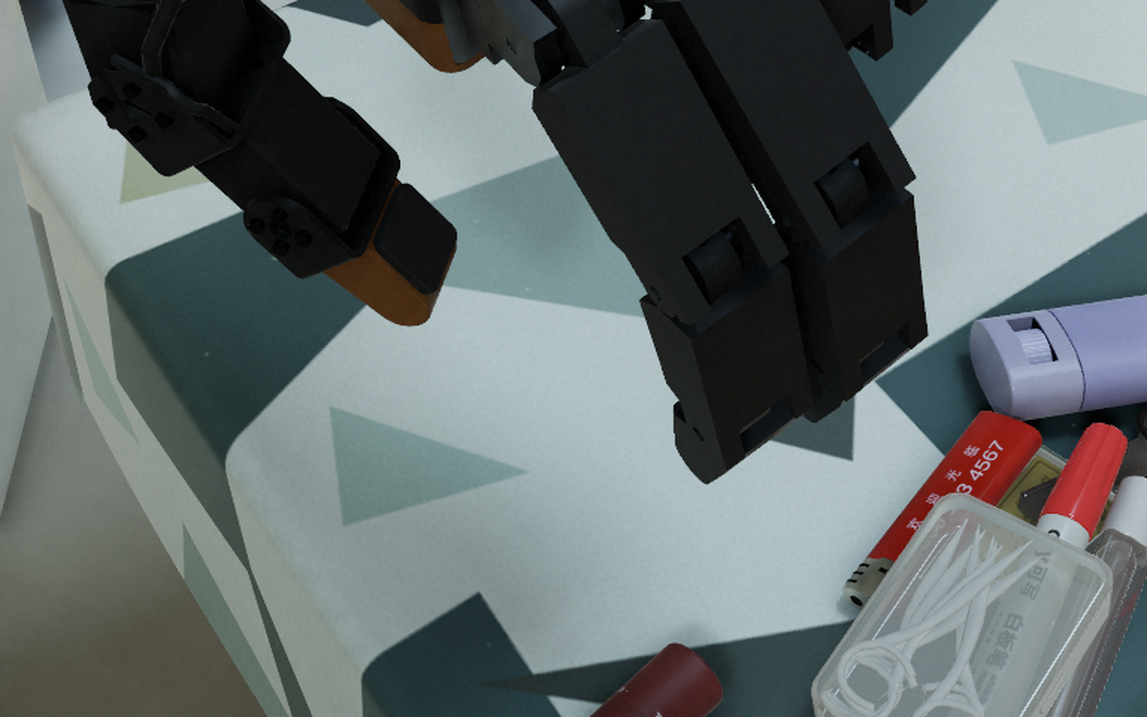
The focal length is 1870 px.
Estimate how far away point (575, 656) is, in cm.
57.0
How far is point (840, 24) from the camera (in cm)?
39.6
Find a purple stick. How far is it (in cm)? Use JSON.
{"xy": [1037, 366], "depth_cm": 60.3}
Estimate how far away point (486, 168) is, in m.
0.690
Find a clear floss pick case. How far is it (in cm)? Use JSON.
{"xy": [938, 610], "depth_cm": 53.5}
